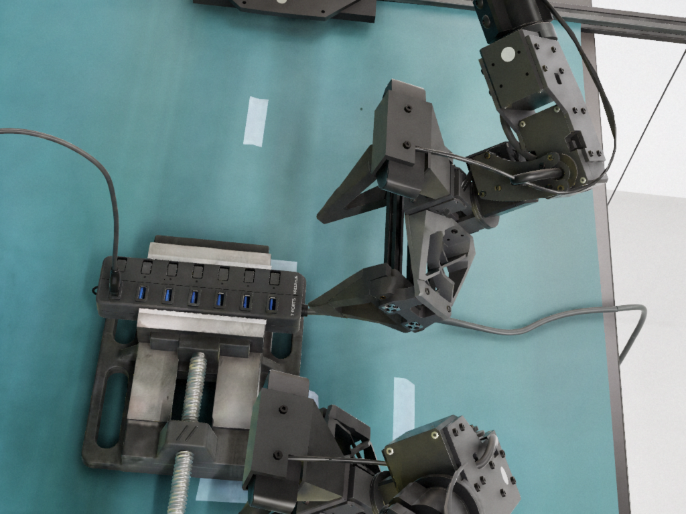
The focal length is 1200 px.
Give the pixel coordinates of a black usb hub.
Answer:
(276, 293)

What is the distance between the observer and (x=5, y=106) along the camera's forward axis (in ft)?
3.684

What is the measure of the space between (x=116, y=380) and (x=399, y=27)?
1.595 ft

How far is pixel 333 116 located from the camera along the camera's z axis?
1.155 m

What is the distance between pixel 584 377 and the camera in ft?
3.345

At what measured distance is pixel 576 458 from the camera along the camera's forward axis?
97.7 centimetres

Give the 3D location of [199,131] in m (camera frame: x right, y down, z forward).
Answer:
(-0.135, -0.118, 1.129)

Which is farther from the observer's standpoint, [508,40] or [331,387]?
[331,387]

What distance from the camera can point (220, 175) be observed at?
3.616 feet

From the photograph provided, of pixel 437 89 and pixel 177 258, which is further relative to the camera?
pixel 437 89

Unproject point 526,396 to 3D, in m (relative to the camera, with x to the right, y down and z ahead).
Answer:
(0.154, 0.117, 1.004)

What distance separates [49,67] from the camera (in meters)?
1.155

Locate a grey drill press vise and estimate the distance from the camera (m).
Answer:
(176, 449), 0.898 m

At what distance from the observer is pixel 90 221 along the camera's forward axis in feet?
3.479

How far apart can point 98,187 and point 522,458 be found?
0.445m

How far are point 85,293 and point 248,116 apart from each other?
244 millimetres

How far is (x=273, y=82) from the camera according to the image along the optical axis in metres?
1.171

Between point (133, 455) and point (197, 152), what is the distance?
321 millimetres

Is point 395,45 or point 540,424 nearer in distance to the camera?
point 540,424

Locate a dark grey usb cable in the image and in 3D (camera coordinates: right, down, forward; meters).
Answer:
[45,136], at (-0.198, -0.080, 0.797)
